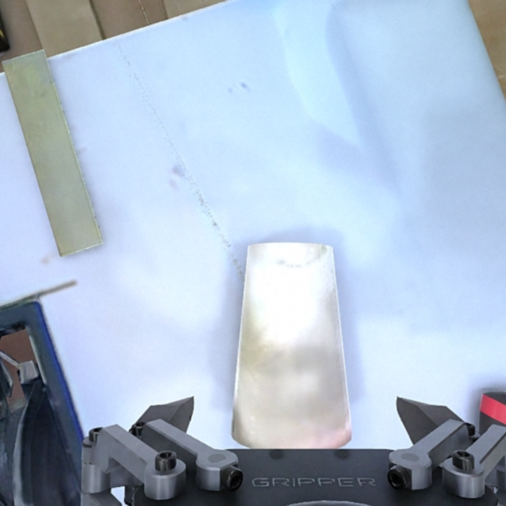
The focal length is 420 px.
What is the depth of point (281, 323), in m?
0.24
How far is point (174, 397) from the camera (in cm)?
29.9
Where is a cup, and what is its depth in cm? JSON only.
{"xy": [291, 364], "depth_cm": 23.5}
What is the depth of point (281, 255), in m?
0.25
